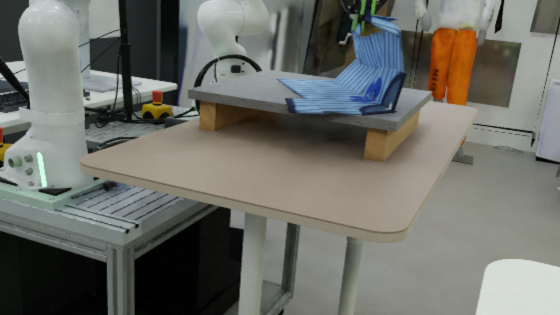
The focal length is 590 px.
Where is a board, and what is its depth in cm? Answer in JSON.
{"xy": [232, 94], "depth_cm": 127.9}
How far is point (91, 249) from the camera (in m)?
1.205
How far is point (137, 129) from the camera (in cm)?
188.7
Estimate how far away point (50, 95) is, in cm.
121.2
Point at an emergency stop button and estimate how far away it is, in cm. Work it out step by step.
Position in the image: (151, 113)
Opposite edges: (157, 90), (157, 119)
Apparent size = 119 - 90 = 29 px
Actual size ≈ 9.6 cm
Depth = focal length · actual size / apparent size = 590 · 9.6 / 29 = 195.3 cm
